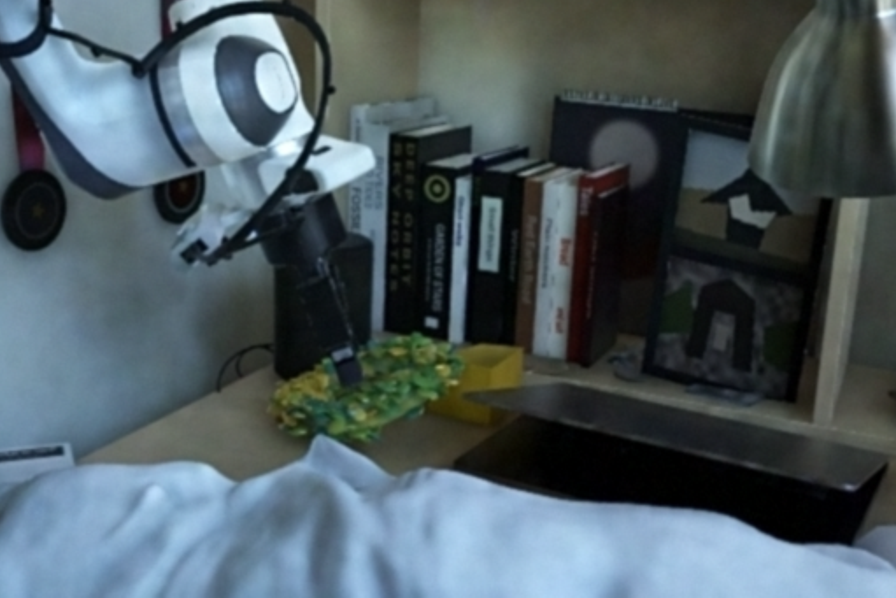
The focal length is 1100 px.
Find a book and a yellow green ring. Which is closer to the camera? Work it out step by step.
Book: at (414, 146), depth ≈ 128.0 cm
Yellow green ring: at (312, 412), depth ≈ 102.6 cm
Compare the depths: 102.6 < 128.0
Answer: yellow green ring
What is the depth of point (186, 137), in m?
0.81
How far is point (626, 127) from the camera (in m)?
1.37
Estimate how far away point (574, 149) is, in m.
1.40
